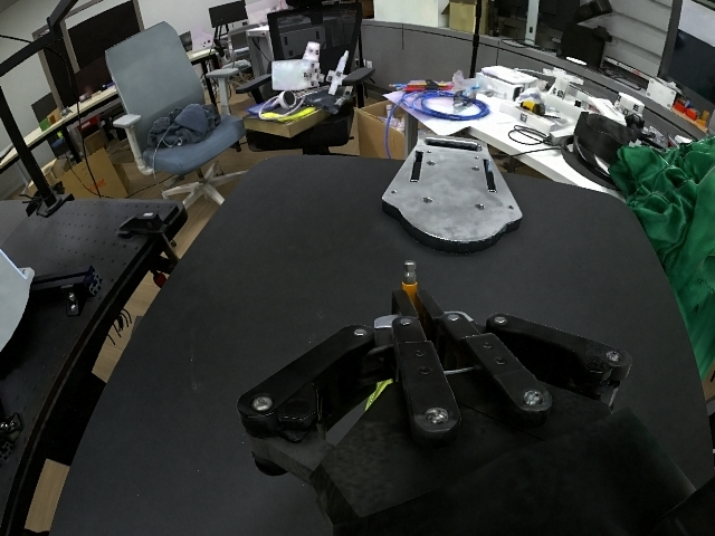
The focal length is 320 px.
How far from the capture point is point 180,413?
0.825 feet

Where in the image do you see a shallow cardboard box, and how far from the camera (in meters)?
(318, 106), 1.287 meters

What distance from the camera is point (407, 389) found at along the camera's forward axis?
7.7 cm

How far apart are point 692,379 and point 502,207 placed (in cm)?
34.3

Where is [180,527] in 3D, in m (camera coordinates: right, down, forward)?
(-0.150, 0.220, 0.178)

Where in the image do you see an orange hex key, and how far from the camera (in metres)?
(411, 289), 0.158 metres

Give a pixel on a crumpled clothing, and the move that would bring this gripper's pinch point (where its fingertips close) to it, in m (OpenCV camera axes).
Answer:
(201, 122), offset (-0.761, -0.707, 1.111)

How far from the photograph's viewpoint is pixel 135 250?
0.37 metres

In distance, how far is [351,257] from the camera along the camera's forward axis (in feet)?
1.22

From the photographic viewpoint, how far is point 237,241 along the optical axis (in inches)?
15.97

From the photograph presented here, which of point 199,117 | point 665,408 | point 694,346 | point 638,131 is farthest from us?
point 199,117

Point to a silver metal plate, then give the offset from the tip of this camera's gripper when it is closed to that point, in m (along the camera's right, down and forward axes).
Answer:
(472, 221), offset (0.113, -0.077, 0.204)

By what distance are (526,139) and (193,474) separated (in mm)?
822

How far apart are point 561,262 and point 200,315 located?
436 millimetres

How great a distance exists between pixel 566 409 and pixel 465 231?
1.024ft

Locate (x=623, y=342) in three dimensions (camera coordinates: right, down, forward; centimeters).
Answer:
(29.6, 8.3, 26.3)

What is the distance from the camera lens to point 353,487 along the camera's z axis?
5.4cm

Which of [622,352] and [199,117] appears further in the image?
[199,117]

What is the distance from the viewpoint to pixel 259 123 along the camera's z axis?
1.28 m

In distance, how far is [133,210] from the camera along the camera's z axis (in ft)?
1.45

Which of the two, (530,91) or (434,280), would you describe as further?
(530,91)
